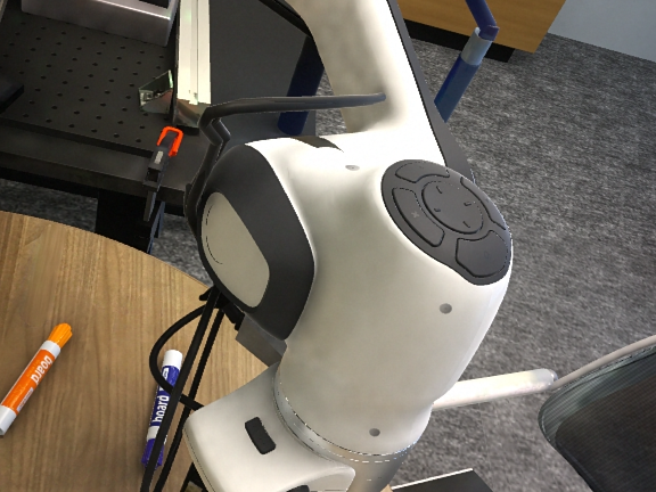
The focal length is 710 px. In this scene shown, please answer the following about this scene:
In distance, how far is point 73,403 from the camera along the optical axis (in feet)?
2.104

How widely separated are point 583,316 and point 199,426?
1835 millimetres

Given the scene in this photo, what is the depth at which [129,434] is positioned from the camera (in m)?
0.639

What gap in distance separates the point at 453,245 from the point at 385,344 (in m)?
0.055

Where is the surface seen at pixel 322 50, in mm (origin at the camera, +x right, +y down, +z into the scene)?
(-4, -130, 475)

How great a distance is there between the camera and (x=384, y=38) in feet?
1.459

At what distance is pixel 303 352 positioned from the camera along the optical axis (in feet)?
1.201

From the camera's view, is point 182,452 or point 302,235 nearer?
point 302,235

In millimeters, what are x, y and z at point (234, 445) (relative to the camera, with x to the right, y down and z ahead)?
(-49, 105, 370)

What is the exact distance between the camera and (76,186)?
1.646 metres

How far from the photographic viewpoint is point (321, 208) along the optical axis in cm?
34.5

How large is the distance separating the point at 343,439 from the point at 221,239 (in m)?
0.122

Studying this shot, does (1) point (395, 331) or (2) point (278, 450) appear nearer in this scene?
(1) point (395, 331)

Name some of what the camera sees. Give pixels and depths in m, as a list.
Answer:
- orange marker [35,365]: 0.636 m

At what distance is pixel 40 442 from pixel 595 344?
1.678 m

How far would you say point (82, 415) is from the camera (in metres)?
0.637

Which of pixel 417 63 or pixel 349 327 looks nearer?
pixel 349 327

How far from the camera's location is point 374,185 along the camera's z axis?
1.058ft
